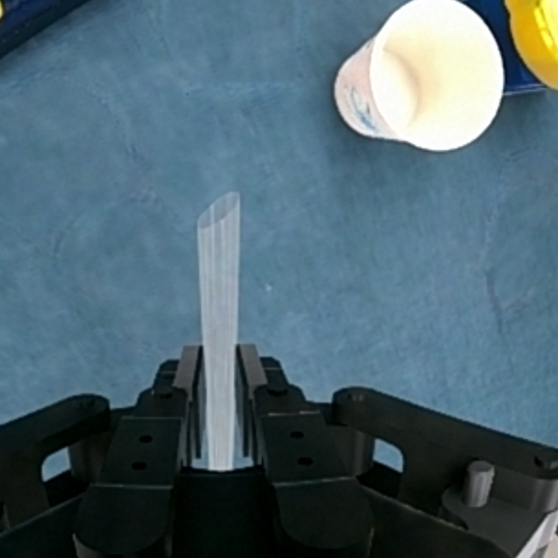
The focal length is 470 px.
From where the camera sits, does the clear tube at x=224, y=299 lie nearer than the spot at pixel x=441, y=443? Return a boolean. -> false
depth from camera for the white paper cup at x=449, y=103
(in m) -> about 0.234 m
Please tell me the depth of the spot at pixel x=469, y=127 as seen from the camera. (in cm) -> about 20.6 cm
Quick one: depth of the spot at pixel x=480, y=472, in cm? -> about 7.5 cm
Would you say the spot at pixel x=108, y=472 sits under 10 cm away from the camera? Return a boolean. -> true
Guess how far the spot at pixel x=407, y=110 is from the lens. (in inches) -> about 10.5 in
